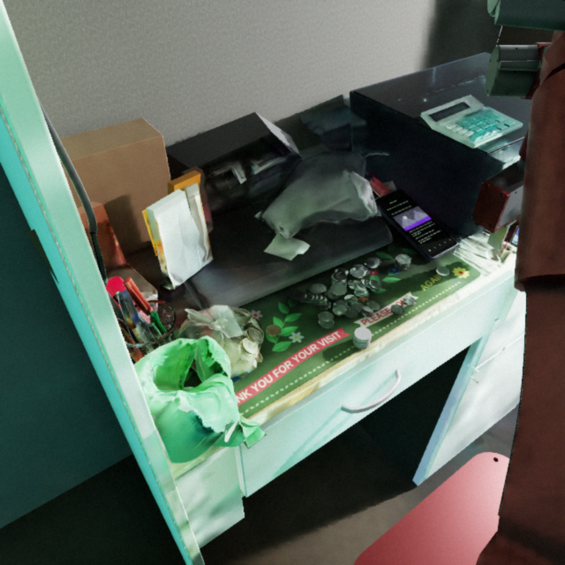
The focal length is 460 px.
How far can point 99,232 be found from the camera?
0.678 metres

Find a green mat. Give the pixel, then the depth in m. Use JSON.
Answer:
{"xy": [309, 341], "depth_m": 0.688}

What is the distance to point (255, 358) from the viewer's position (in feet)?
2.096

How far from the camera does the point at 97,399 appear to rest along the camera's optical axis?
1306 mm

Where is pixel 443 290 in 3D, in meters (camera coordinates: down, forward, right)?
(0.014, 0.768, 0.268)

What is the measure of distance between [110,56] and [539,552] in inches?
33.59

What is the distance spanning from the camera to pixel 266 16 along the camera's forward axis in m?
0.889

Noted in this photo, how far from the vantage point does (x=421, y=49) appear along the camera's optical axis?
3.869ft

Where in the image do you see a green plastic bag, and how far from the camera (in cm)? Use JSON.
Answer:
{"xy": [164, 370], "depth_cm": 54.7}

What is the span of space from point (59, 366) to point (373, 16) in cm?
112.0

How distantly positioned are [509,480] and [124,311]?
18.18 inches

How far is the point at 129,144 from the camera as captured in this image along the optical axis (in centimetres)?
72.5

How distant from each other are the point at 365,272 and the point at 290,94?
477mm

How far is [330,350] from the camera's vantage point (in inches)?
26.57

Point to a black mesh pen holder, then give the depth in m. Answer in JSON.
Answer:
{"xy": [170, 327], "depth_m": 0.576}

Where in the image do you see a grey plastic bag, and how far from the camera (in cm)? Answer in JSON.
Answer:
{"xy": [313, 180], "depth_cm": 89.4}

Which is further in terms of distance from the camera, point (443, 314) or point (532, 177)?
point (443, 314)

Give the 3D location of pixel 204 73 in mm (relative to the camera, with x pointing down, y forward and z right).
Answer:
(-399, 882, -149)

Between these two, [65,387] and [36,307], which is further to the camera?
[65,387]

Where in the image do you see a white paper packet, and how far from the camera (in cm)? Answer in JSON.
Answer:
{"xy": [192, 242], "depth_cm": 72.3}

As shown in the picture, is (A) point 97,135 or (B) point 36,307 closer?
(A) point 97,135

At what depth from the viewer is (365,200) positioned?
0.760m
